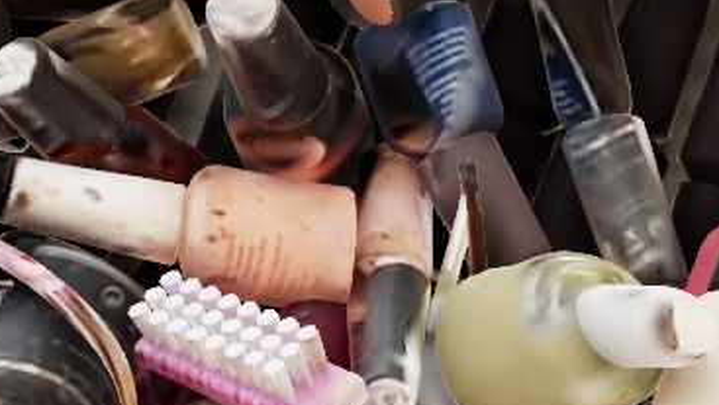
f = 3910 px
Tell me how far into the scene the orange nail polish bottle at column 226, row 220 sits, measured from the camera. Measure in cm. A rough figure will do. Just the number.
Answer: 77
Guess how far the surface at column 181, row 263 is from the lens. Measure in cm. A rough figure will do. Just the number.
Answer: 78
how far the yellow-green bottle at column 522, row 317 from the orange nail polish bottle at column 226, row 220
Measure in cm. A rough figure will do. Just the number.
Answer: 7
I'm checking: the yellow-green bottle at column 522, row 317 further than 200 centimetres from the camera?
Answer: no
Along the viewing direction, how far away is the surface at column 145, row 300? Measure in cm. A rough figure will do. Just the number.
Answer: 77
